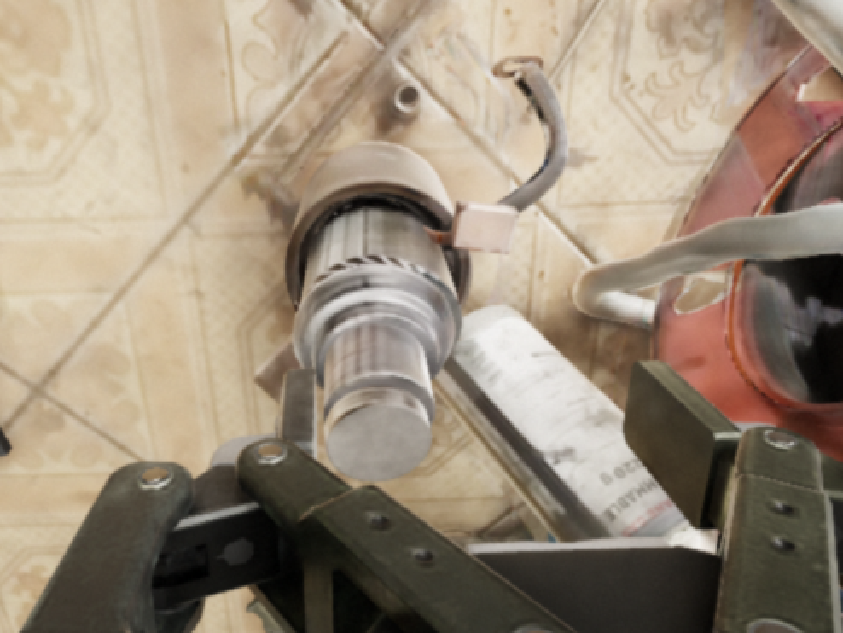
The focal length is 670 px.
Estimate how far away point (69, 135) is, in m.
0.360
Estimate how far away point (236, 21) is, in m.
0.337
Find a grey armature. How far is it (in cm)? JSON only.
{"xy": [367, 347], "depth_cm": 20.3}
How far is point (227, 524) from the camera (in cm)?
10.9
